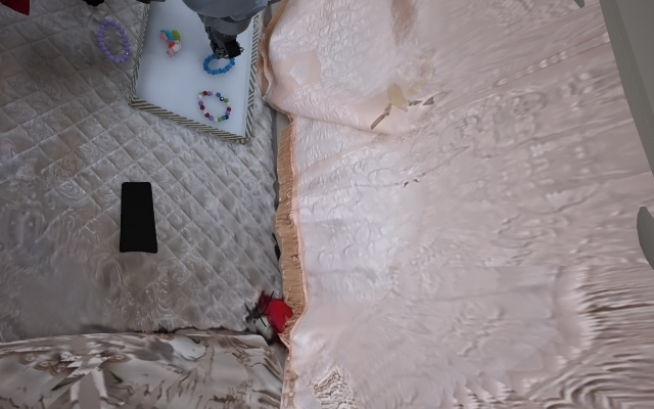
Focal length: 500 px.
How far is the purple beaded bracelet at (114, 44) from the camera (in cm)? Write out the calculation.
Actual size ≈ 8.0 cm
Endpoints: (105, 21), (122, 63)
Size in pixels = √((122 - 105)² + (63 - 21)²) = 45 px
Depth = focal length · actual size / size in pixels = 500 · 8.0 / 45 = 88.9 cm
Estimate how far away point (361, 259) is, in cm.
85.2
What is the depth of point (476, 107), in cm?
75.4
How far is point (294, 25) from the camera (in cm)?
107.7
